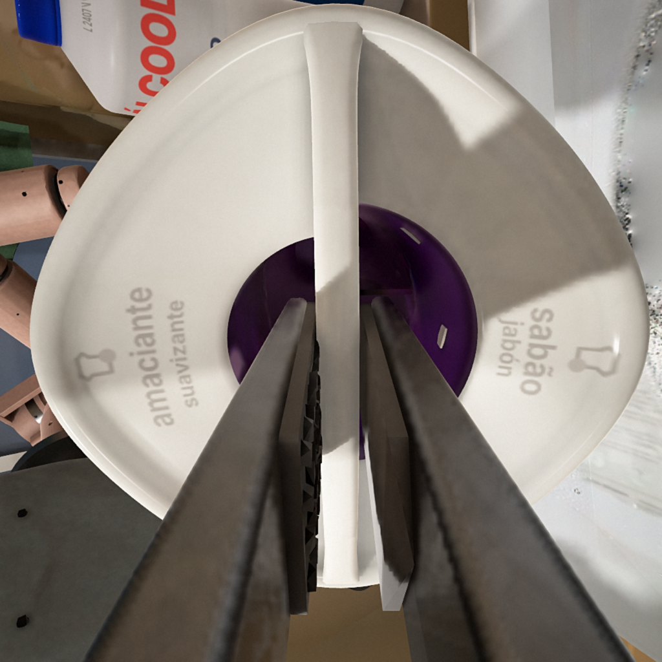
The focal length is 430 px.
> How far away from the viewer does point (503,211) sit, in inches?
about 3.3 in
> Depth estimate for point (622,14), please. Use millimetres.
about 241 mm
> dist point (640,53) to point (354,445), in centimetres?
about 29.7 cm
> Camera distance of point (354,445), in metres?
about 0.077 m
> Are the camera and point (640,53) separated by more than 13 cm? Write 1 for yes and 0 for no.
1
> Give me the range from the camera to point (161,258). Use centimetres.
about 8.8 cm
